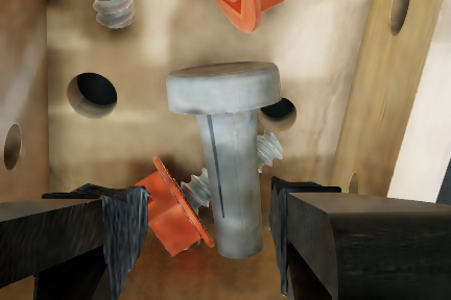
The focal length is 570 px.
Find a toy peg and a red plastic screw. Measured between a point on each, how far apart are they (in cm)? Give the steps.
Toy peg: pixel (237, 225), depth ≈ 16.5 cm
Red plastic screw: pixel (166, 224), depth ≈ 16.5 cm
Gap across the image ≈ 2.1 cm
Depth gap = 16.5 - 16.5 = 0.0 cm
Total distance = √(gap across the image² + depth gap²) = √(2.1² + 0.0²) = 2.1 cm
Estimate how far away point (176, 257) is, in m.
0.18
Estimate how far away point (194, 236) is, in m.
0.17
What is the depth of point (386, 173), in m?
0.13
